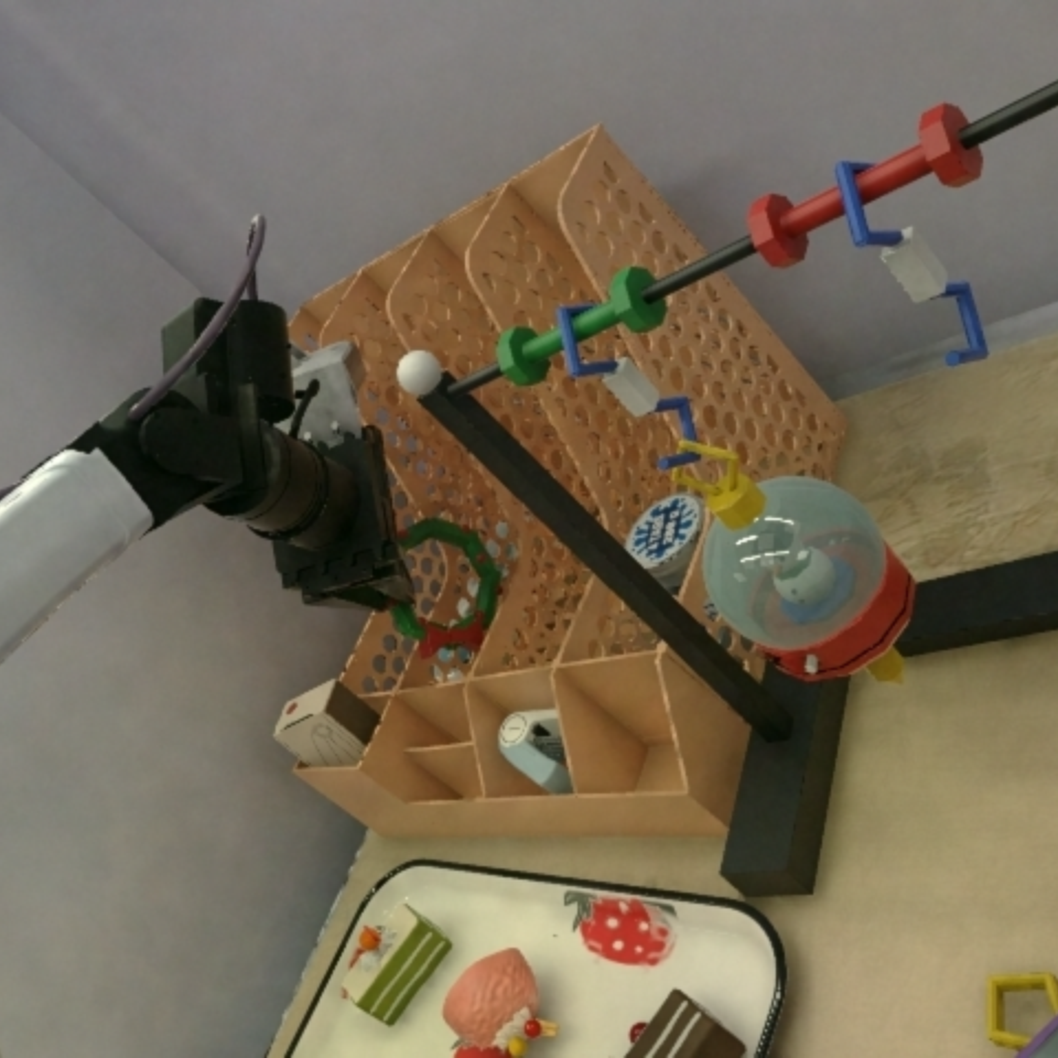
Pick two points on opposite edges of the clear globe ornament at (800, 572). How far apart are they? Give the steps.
Actual size ≈ 11.4 cm
Edges: (717, 447), (856, 656)
Size in the image = √((856 - 717)² + (656 - 447)²) = 251 px
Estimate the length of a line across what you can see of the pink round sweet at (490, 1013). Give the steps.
Actual size ≈ 5.2 cm
Edges: (456, 1034), (537, 985)
Size in the image = √((537 - 456)² + (1034 - 985)²) = 95 px
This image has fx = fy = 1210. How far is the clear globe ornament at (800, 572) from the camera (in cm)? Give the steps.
Distance from the camera = focal length · actual size / size in the image = 1210 · 11.4 / 251 = 55.0 cm
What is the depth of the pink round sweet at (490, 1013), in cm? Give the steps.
Distance from the camera = focal length · actual size / size in the image = 1210 · 5.2 / 95 = 66.2 cm
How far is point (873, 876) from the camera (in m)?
0.589
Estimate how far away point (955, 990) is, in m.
0.524
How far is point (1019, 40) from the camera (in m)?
0.658
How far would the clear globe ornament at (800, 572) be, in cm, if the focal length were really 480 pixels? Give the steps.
Distance from the camera = focal length · actual size / size in the image = 480 · 11.4 / 251 = 21.8 cm
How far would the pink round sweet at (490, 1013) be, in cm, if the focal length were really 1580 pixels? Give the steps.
Distance from the camera = focal length · actual size / size in the image = 1580 · 5.2 / 95 = 86.5 cm
